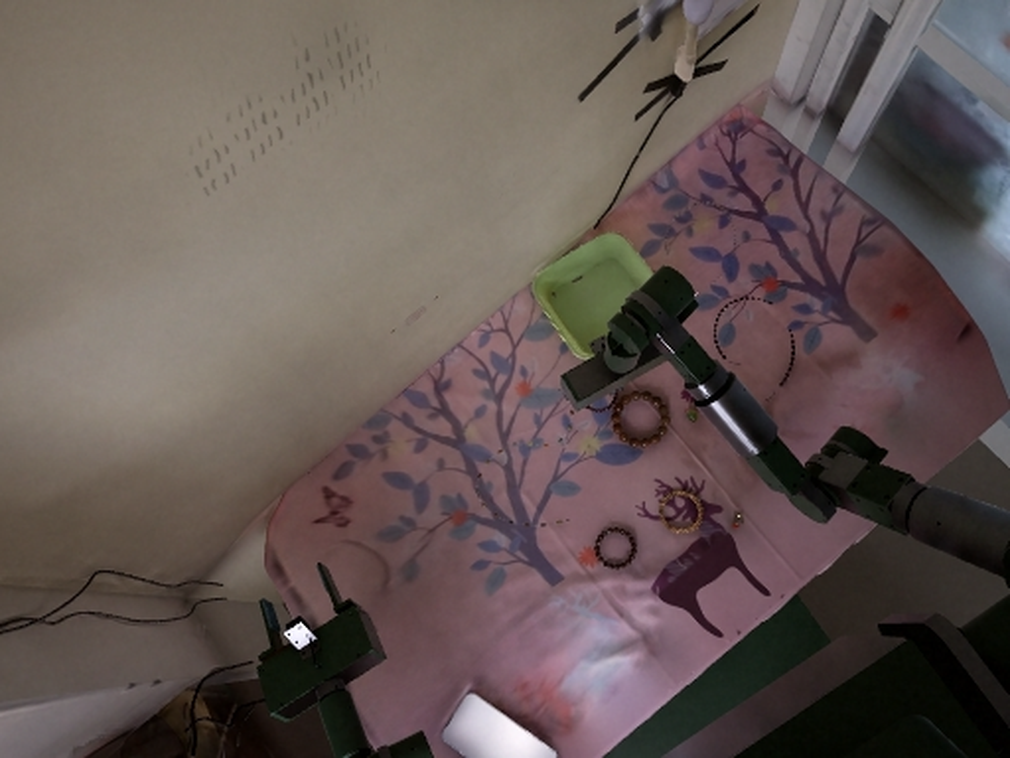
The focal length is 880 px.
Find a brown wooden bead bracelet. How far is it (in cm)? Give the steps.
Position in the image: (618, 417)
Endpoints: (611, 419), (670, 419)
Apparent size = 670 - 611 = 59 px
True size ~ 9.0 cm
Depth = focal length * true size / apparent size = 880 * 9.0 / 59 = 134.2 cm
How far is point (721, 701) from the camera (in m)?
1.50
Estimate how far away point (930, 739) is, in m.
0.50
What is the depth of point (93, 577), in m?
1.12
